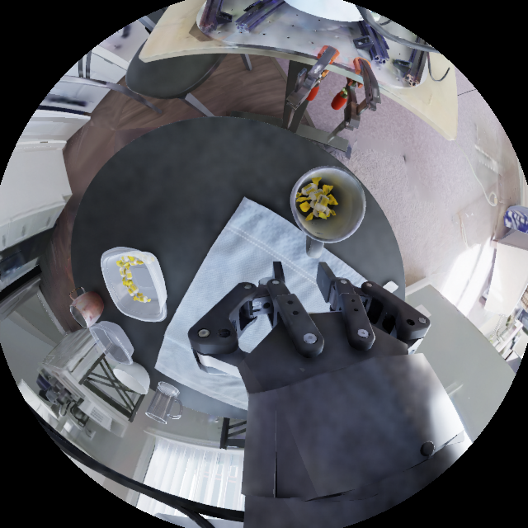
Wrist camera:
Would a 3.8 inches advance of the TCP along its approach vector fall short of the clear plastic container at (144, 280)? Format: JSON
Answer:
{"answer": true}
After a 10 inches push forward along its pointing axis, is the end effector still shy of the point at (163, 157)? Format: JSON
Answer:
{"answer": false}
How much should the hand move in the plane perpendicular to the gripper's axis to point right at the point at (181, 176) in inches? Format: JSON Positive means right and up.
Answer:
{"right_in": -7.1, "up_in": 3.9}
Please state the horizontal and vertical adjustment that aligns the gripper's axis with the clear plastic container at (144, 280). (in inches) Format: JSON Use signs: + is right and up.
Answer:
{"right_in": -12.1, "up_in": -4.4}
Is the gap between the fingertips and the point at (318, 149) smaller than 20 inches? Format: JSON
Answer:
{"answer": true}
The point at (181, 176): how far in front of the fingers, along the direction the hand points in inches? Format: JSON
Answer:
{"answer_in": 6.8}
